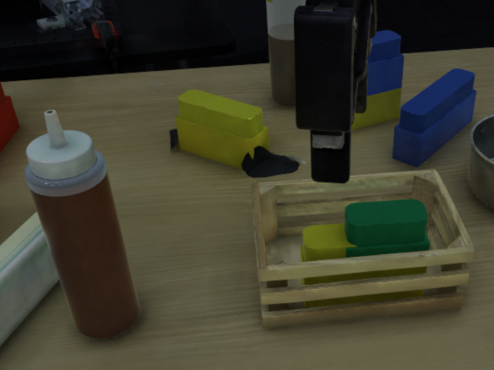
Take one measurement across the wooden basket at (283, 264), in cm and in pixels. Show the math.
Physical size ≈ 15.9 cm
Opposite edges: (256, 255), (469, 236)
Size in the image = √((469 − 256)² + (255 − 236)²) = 214 px
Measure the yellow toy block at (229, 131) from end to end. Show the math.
Physical size ≈ 10.0 cm
Opposite edges: (176, 117), (269, 143)
Size in the image = √((269 − 176)² + (143 − 117)²) = 97 px
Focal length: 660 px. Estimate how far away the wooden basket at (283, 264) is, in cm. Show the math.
Depth = focal length × physical size ÷ size in the image = 660 × 15.9 ÷ 214 = 49.0 cm
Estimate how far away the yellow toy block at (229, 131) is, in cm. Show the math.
Depth = focal length × physical size ÷ size in the image = 660 × 10.0 ÷ 97 = 68.0 cm
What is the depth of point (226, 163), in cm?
68.0
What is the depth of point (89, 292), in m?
0.458
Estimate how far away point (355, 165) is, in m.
0.684
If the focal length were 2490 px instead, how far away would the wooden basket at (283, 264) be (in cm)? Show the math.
Depth = focal length × physical size ÷ size in the image = 2490 × 15.9 ÷ 214 = 185.0 cm
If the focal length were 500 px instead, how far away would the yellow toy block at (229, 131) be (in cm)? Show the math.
Depth = focal length × physical size ÷ size in the image = 500 × 10.0 ÷ 97 = 51.5 cm
